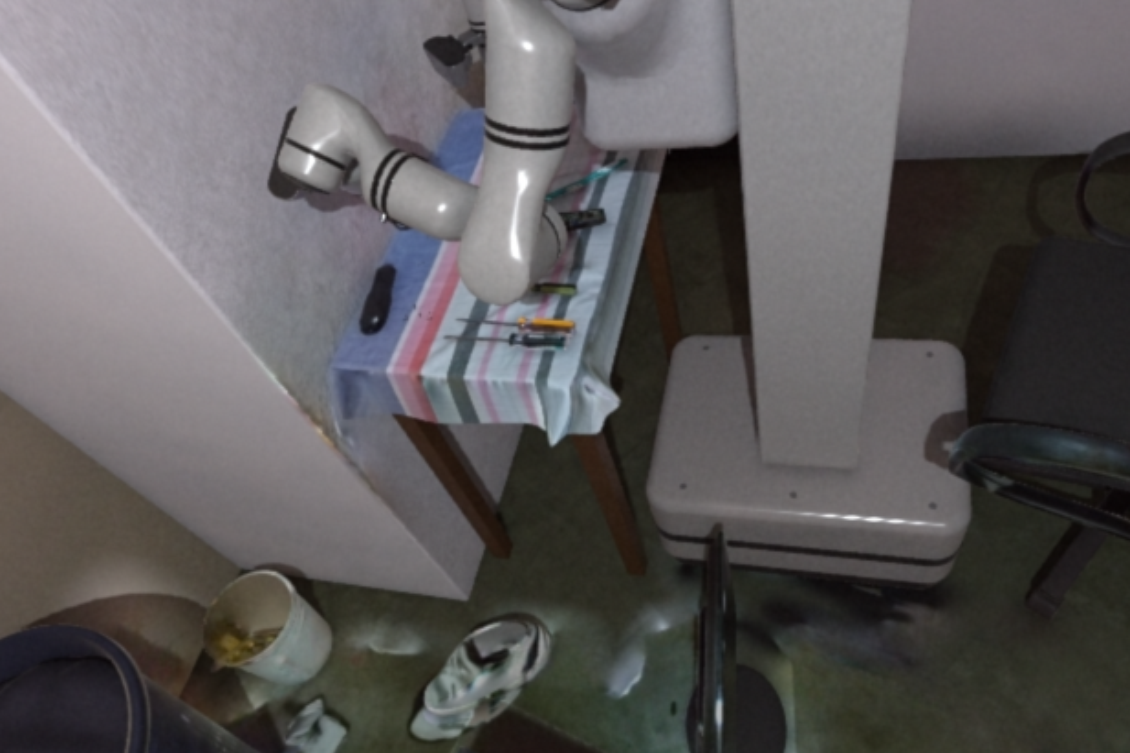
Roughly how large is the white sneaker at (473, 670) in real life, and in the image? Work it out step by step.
Actual size ≈ 26.1 cm
Opposite edges: (425, 695), (551, 632)
Size in the image = √((551 − 425)² + (695 − 632)²) = 141 px
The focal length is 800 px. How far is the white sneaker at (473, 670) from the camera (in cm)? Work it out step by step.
Distance = focal length × actual size / size in the image = 800 × 26.1 / 141 = 148.1 cm
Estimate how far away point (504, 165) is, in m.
0.64
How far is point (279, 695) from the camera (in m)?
1.63
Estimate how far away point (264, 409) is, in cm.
112.7
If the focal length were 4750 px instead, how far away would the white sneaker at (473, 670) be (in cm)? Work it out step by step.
Distance = focal length × actual size / size in the image = 4750 × 26.1 / 141 = 879.3 cm
